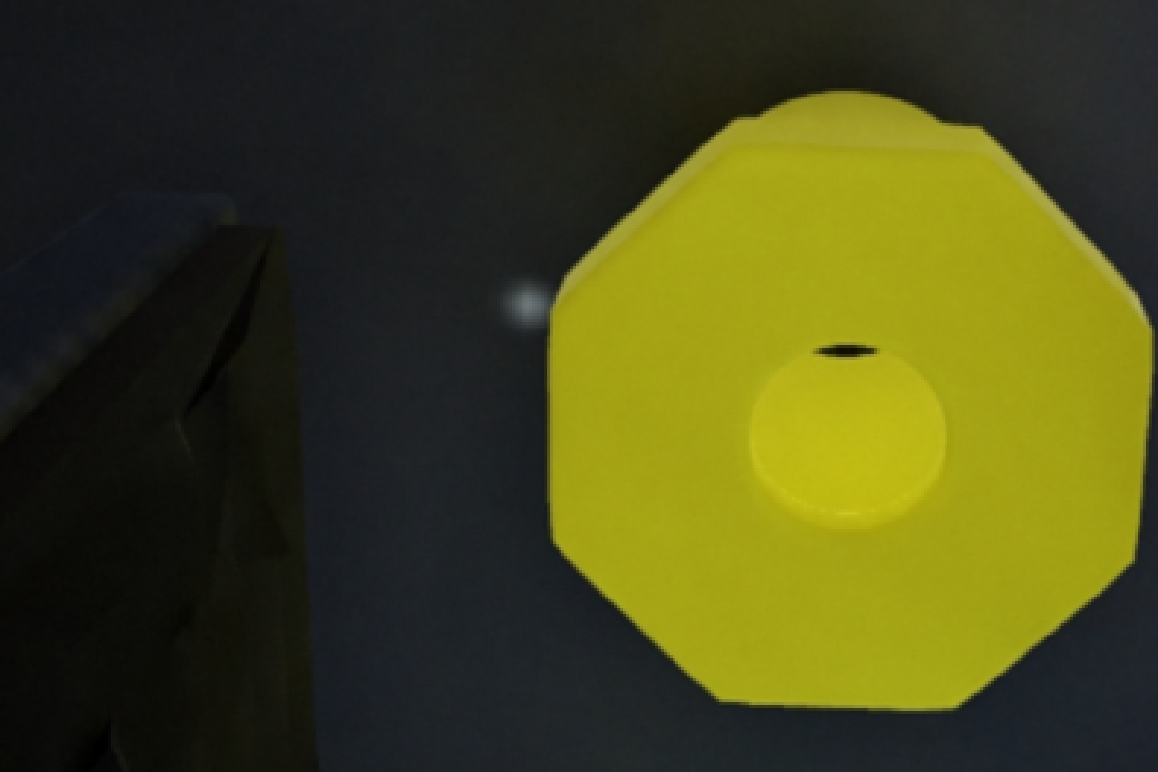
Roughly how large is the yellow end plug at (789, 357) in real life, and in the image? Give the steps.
True span ≈ 2.4 cm
Edges: (643, 198), (1046, 635)
Apparent span = √((1046 − 643)² + (635 − 198)²) = 594 px
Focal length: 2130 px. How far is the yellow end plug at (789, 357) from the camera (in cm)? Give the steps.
Depth = focal length × true span ÷ apparent span = 2130 × 2.4 ÷ 594 = 8.6 cm
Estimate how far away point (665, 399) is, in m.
0.08
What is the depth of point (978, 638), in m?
0.09
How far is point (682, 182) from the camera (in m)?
0.08
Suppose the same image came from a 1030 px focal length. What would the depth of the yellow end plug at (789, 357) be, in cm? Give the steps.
Depth = focal length × true span ÷ apparent span = 1030 × 2.4 ÷ 594 = 4.2 cm
